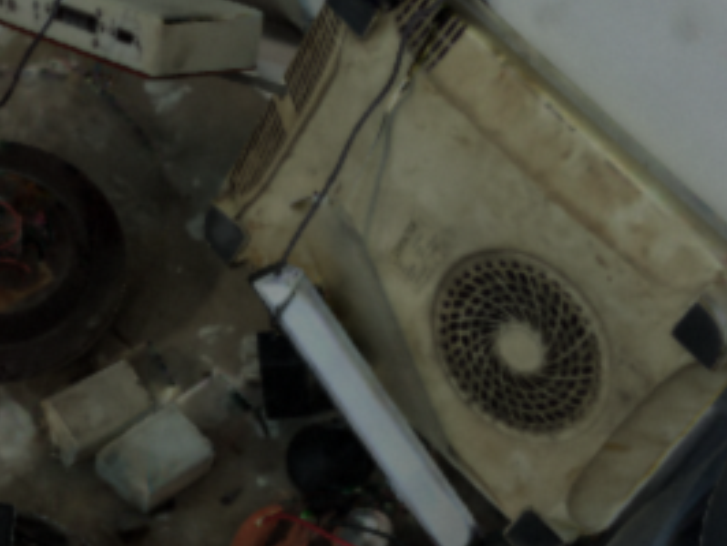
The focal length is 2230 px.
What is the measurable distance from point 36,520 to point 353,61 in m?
0.377

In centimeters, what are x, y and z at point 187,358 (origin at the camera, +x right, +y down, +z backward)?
(-13.0, 6.3, -163.8)

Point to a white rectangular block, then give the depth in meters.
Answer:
[148, 470], 1.552 meters

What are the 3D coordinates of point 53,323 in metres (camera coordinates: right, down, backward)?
(-0.219, 0.036, -1.579)

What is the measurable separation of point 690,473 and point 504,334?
10.23 inches

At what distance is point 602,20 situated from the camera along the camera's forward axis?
1392 millimetres

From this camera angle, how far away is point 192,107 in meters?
1.736

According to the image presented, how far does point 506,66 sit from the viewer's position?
145.6 centimetres

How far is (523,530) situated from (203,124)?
1.363ft

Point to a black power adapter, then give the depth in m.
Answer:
(285,367), 1.561 m

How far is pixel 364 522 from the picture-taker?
5.198ft

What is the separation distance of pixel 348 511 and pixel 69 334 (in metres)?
0.237

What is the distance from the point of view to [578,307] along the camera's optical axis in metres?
1.464

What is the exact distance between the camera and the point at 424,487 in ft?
5.097

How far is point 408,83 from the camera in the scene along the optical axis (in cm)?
147.7

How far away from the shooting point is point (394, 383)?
1.585 metres
